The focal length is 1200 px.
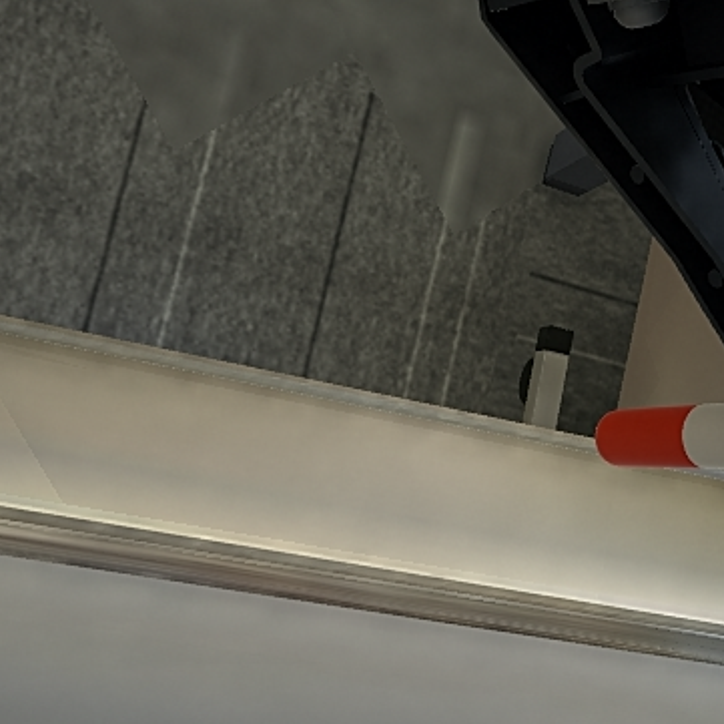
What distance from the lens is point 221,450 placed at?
259mm

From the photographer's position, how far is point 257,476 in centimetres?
26.0

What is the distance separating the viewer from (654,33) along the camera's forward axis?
159 millimetres

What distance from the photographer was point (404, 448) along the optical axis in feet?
0.879

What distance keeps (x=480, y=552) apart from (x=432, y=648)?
2.82 inches

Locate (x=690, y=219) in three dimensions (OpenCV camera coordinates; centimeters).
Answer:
(4.5, -2.0, 16.3)

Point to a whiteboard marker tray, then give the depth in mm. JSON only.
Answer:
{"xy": [351, 510], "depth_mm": 265}

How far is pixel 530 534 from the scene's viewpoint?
27.4 centimetres

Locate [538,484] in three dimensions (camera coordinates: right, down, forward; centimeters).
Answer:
(4.1, 2.8, 27.5)

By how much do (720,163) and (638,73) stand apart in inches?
0.71

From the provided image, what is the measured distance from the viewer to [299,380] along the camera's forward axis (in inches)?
10.21

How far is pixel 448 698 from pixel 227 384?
0.117 metres

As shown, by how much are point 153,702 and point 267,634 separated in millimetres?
62

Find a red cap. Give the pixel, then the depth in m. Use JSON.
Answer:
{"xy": [642, 446], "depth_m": 0.204}

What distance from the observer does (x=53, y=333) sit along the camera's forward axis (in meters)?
0.248

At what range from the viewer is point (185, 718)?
0.118 metres
